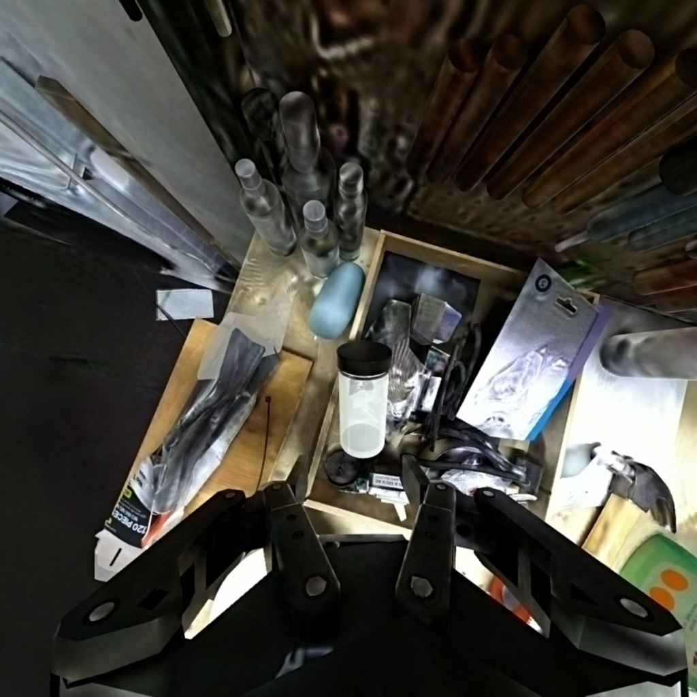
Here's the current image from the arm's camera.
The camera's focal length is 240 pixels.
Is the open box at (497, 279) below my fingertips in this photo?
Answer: No
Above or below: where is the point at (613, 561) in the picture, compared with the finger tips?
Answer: Below
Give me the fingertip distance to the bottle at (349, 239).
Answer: ~20.1 cm
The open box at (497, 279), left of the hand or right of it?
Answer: Right
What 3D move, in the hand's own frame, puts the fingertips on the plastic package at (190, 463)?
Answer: 15.8 cm to the left / 3.2 cm down / 8.0 cm forward
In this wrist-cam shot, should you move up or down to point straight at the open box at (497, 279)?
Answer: Up
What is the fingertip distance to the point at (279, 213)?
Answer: ~21.9 cm
